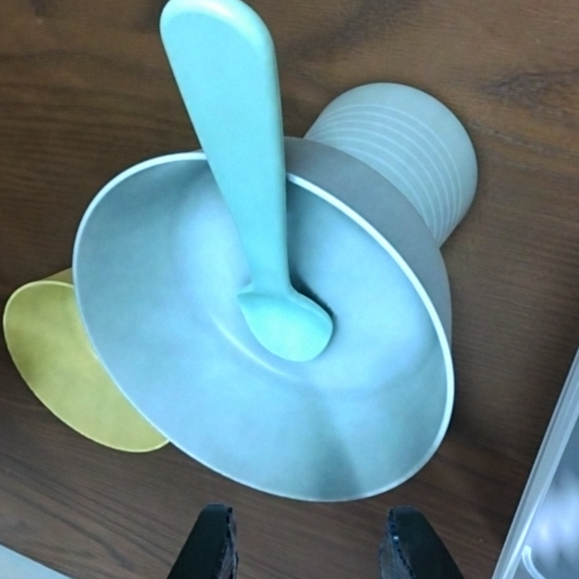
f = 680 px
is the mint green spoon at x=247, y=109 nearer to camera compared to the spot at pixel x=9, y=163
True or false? True
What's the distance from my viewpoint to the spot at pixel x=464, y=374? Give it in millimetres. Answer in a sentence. Looking through the camera, the spot at pixel x=464, y=374 is about 336 millimetres away.
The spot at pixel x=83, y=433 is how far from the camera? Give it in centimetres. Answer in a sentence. Relative to the camera, the spot at pixel x=83, y=433 sits at a depth of 41.9 centimetres.
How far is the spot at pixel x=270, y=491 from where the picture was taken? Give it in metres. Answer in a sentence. Looking through the camera, the spot at pixel x=270, y=491 is about 0.225 metres away.
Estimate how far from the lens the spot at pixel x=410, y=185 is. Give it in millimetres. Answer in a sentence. In camera coordinates, the spot at pixel x=410, y=185 has a depth of 232 millimetres.
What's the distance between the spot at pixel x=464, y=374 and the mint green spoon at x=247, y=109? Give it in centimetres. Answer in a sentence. The straight-line distance between the spot at pixel x=464, y=374 and the mint green spoon at x=247, y=109 is 24.1 centimetres.
